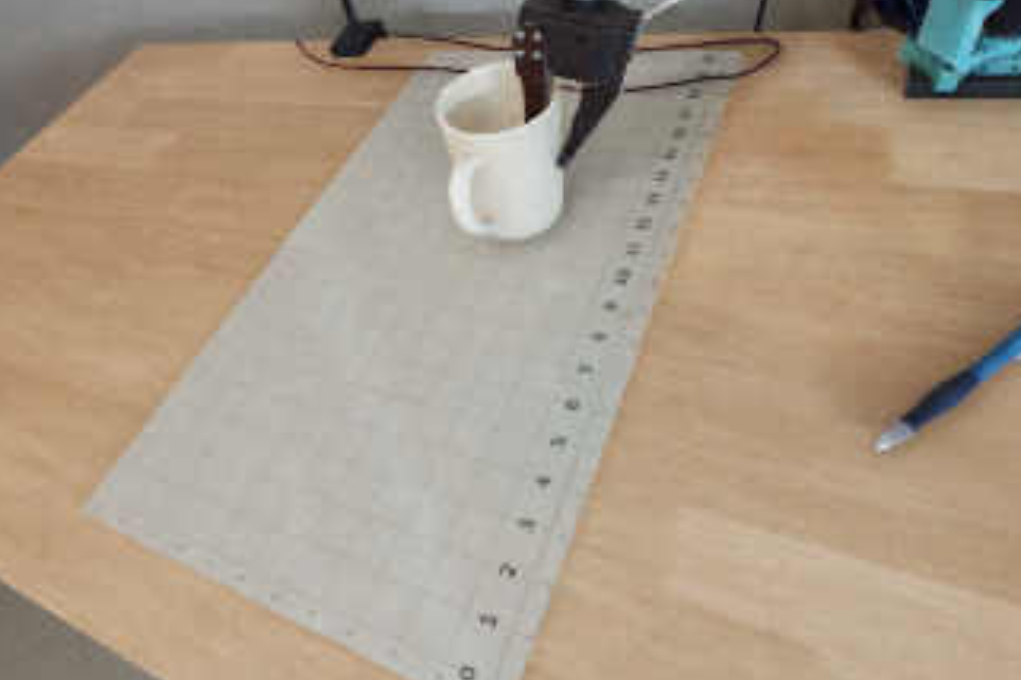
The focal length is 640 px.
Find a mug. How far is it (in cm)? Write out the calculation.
Pixel: (488, 150)
Endpoints: (496, 63), (502, 237)
Size in pixels = sqrt((502 - 496)^2 + (237 - 63)^2) = 174 px
True size ≈ 11.7 cm
Depth = focal length * true size / size in pixels = 640 * 11.7 / 174 = 43.0 cm
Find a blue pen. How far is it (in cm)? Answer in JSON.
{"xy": [911, 421], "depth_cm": 31.2}
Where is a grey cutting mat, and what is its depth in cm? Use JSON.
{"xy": [332, 484], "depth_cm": 38.3}
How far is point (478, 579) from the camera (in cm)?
32.6
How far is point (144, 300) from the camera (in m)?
0.544
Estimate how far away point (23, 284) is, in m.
0.607
